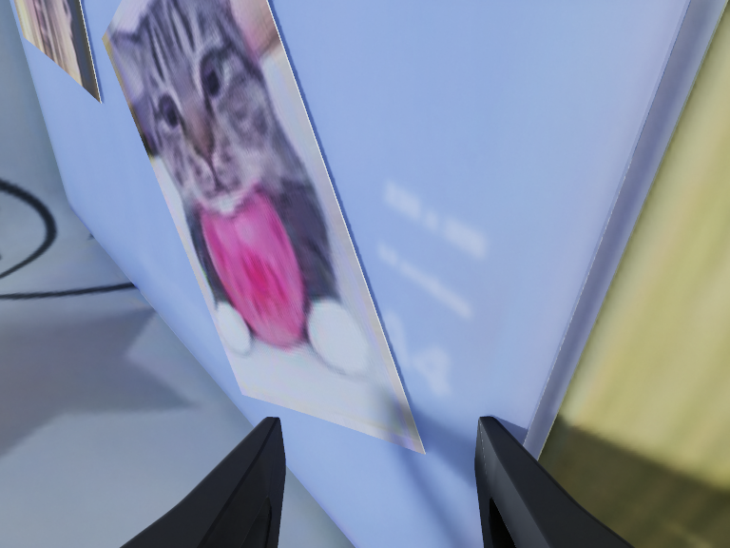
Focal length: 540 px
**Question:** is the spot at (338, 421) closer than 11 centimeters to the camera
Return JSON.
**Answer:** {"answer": false}

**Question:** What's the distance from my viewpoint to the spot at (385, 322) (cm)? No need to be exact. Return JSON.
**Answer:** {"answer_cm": 12}

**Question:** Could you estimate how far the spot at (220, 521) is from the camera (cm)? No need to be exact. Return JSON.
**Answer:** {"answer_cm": 7}

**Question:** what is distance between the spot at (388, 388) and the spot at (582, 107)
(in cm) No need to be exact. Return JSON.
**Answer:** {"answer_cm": 8}

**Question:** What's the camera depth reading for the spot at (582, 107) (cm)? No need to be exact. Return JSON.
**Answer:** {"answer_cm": 7}

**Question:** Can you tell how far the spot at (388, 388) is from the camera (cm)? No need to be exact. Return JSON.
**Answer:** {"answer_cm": 13}

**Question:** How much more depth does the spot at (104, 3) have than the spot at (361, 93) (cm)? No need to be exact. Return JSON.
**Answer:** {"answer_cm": 8}

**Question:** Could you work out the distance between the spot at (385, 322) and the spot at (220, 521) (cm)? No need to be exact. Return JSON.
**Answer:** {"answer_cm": 6}

